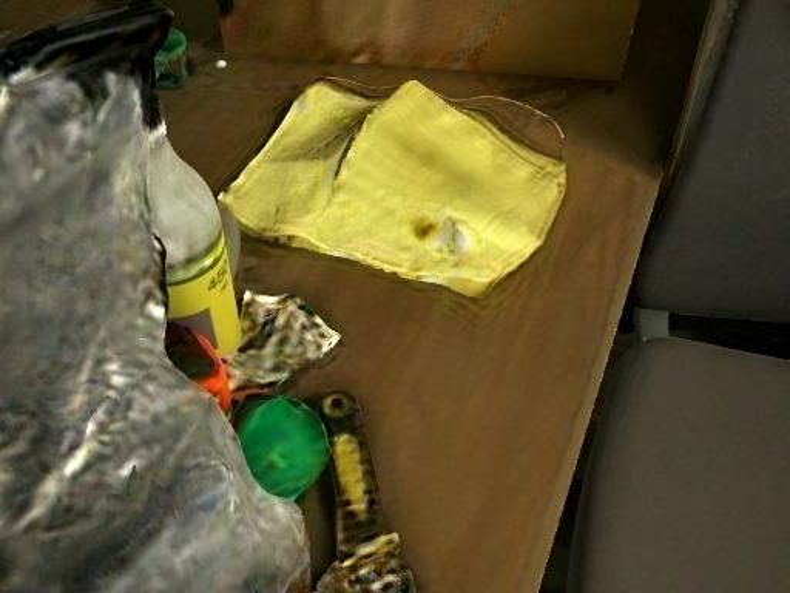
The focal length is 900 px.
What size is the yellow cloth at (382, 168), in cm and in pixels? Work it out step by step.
True size ~ 22.5 cm
Edge pixels: (271, 137), (555, 216)
Size in pixels = sqrt((555 - 271)**2 + (216 - 137)**2) = 295 px
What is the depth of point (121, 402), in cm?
40.3
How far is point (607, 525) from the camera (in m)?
0.635
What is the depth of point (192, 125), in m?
0.721
